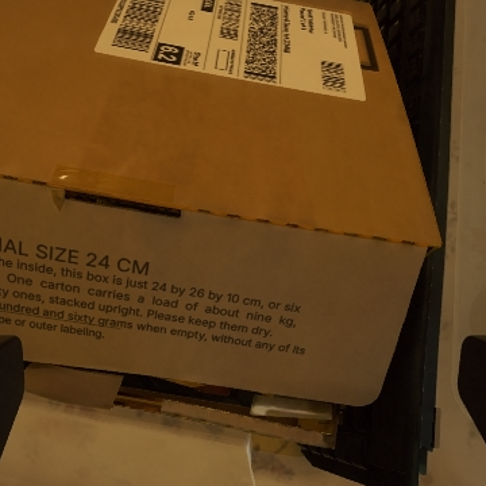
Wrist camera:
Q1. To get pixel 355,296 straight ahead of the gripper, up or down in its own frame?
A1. It's down.

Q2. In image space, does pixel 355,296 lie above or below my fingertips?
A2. Pixel 355,296 appears above the fingertips in the photo.

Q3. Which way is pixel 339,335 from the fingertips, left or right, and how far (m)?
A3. 0.06 m right, approximately.

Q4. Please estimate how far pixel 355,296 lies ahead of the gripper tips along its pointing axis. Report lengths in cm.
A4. 15 cm or so.

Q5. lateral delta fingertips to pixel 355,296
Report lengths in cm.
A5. 6 cm right, approximately.

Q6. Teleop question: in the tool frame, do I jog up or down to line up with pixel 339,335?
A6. The gripper should go down.

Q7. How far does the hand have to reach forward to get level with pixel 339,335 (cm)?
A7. Around 15 cm forward.

